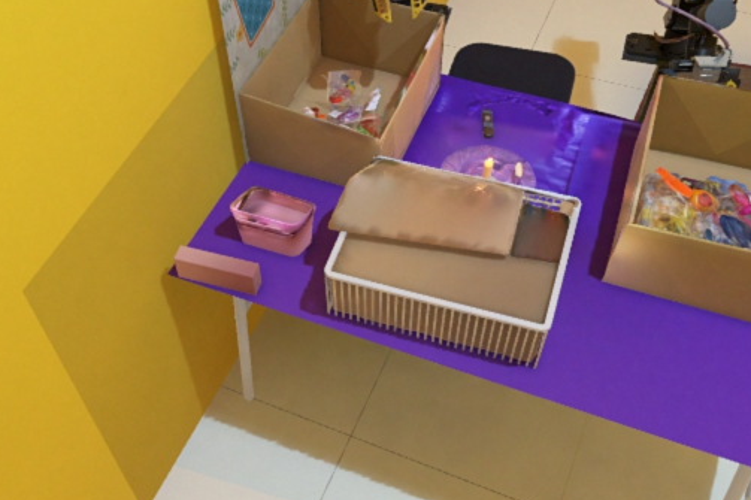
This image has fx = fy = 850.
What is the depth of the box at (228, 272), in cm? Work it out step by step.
Real span ≈ 17.5 cm
Edge pixels: (173, 259), (261, 280)
Span in pixels = √((261 - 173)² + (280 - 259)²) = 90 px
Depth = focal length × real span / span in pixels = 850 × 17.5 / 90 = 165.3 cm
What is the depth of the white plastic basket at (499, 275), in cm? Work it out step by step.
Real span ≈ 41.9 cm
Edge pixels: (328, 226), (561, 284)
Span in pixels = √((561 - 328)² + (284 - 226)²) = 240 px
Depth = focal length × real span / span in pixels = 850 × 41.9 / 240 = 148.4 cm
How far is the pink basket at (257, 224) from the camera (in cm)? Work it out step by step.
Real span ≈ 16.6 cm
Edge pixels: (230, 208), (311, 232)
Span in pixels = √((311 - 230)² + (232 - 208)²) = 84 px
Depth = focal length × real span / span in pixels = 850 × 16.6 / 84 = 168.0 cm
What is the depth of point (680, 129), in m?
1.710
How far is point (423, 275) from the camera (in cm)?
149.0
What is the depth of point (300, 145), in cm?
173.5
